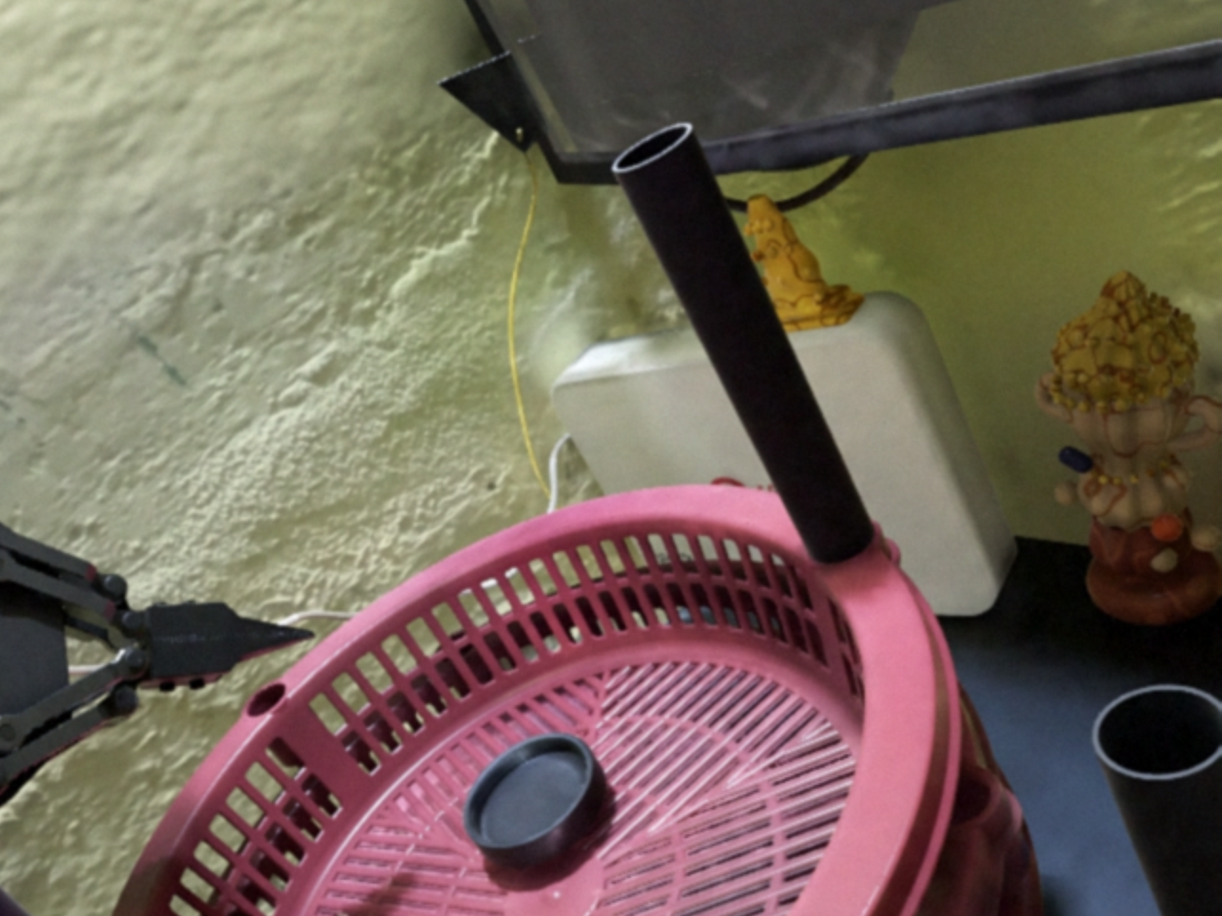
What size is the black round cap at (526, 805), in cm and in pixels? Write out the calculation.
Actual size: about 5.4 cm
Edge pixels: (473, 841), (596, 760)
Size in the image = sqrt((596 - 473)^2 + (841 - 760)^2) = 147 px
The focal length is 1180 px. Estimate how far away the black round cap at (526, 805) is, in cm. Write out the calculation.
Distance = focal length * actual size / size in the image = 1180 * 5.4 / 147 = 43.3 cm
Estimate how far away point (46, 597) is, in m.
0.37
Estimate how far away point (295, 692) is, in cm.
50.0
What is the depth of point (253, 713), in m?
0.51
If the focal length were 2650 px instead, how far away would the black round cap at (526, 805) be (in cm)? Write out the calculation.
Distance = focal length * actual size / size in the image = 2650 * 5.4 / 147 = 97.3 cm
